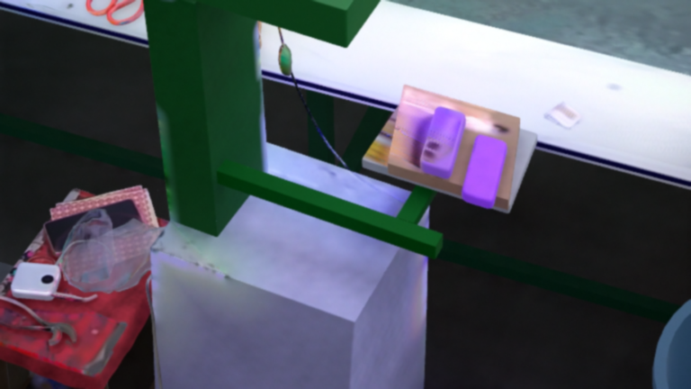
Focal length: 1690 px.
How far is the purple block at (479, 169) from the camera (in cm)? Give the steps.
Actual span ≈ 5.2 cm
Edge pixels: (467, 167), (501, 175)
Span in the image = √((501 − 467)² + (175 − 167)²) = 35 px
Distance from the camera = focal length × actual span / span in the image = 1690 × 5.2 / 35 = 251.1 cm
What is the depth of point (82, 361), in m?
2.821
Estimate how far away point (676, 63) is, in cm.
297.3
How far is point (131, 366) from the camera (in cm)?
315.6
